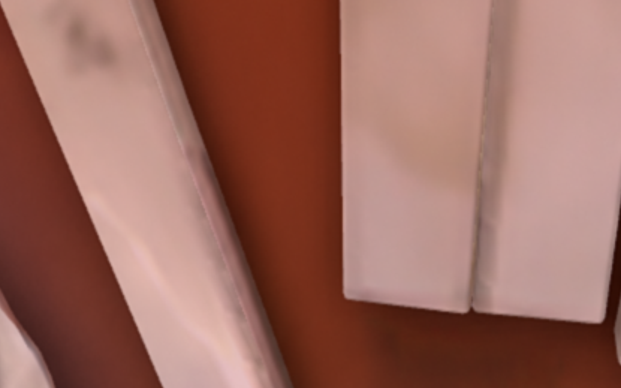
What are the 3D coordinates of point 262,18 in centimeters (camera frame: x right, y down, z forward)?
(-0.5, -1.9, 10.3)

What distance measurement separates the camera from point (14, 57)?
0.113 meters

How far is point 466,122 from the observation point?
0.317 feet

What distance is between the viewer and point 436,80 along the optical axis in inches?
3.74

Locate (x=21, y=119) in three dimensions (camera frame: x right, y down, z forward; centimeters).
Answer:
(-3.5, -0.9, 11.8)

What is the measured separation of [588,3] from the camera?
0.290 ft

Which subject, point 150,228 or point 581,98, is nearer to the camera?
point 581,98

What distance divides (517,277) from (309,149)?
2.7 centimetres

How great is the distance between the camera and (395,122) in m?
0.099

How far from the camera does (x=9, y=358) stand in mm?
120

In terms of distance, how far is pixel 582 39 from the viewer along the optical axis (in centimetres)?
9.0

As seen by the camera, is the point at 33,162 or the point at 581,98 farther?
the point at 33,162

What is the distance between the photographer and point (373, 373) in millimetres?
126

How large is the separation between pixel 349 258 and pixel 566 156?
2.6cm

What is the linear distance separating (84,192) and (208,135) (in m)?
0.016

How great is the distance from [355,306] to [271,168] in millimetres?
21

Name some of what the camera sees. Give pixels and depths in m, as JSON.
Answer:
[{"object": "wooden strip", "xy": [566, 194], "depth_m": 0.099}]
